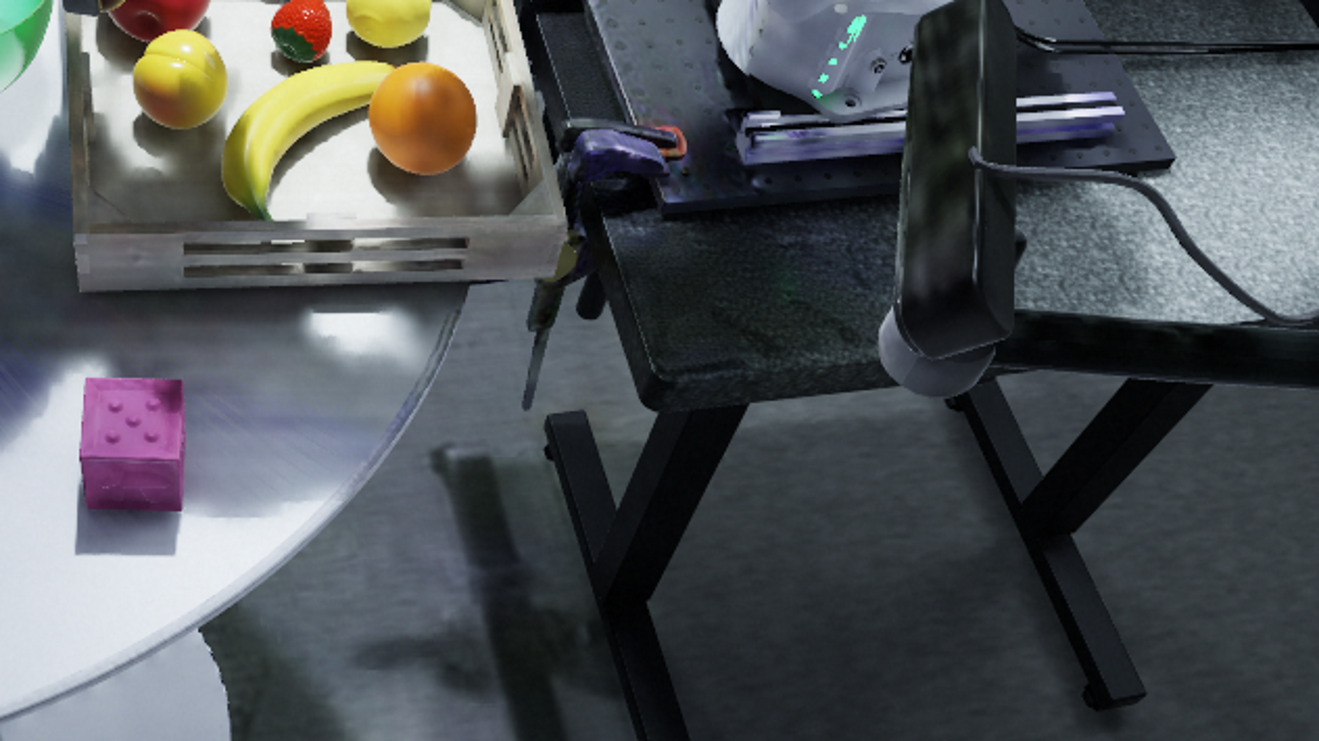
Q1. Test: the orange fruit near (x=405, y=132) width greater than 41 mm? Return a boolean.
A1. true

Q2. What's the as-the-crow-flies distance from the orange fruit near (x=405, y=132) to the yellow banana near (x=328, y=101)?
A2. approx. 72 mm

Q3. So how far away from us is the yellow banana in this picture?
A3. approx. 1016 mm

